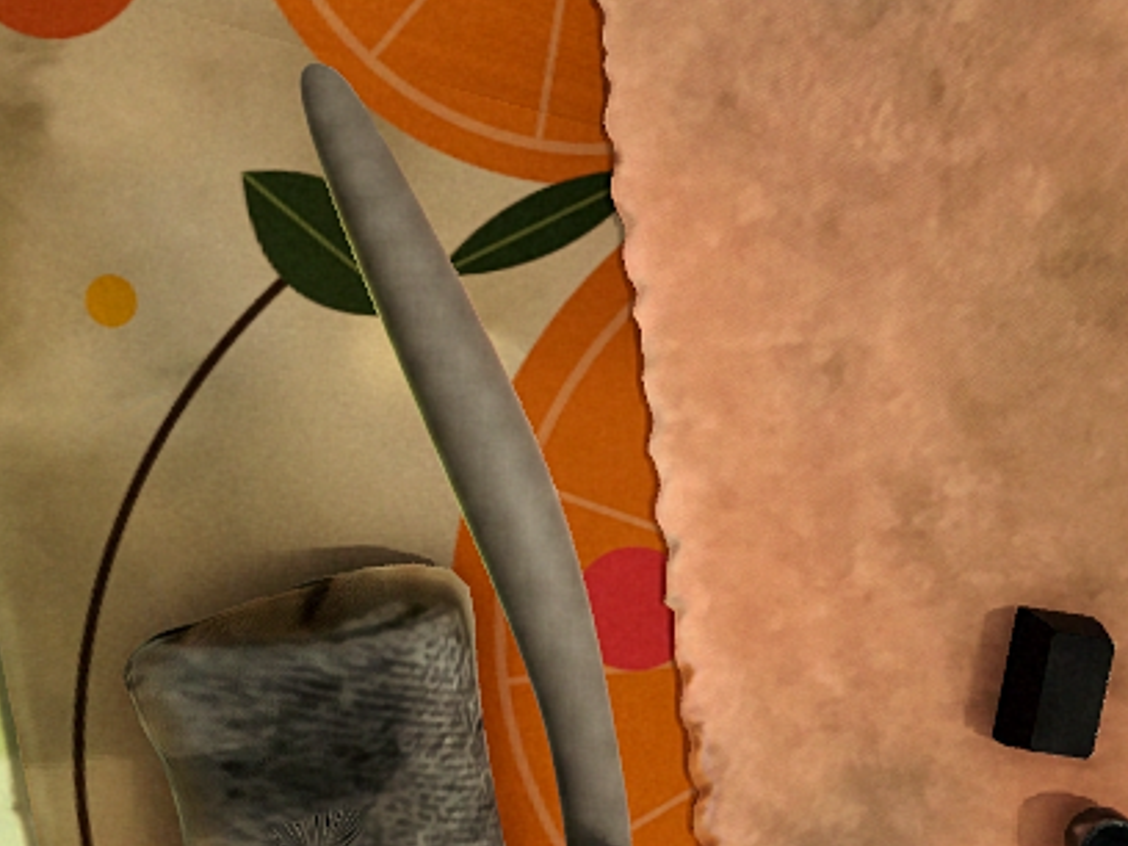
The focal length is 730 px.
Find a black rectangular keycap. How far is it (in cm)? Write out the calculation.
Pixel: (1049, 695)
Edges: (1041, 751), (1069, 613)
Size in pixels = √((1069 - 1041)² + (751 - 613)²) = 141 px
Physical size ≈ 3.1 cm
Distance = focal length × physical size / size in pixels = 730 × 3.1 / 141 = 16.0 cm
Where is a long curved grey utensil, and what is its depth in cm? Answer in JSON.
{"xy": [590, 792], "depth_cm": 9.4}
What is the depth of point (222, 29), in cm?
16.1
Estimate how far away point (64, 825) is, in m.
0.176
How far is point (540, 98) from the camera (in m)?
0.162
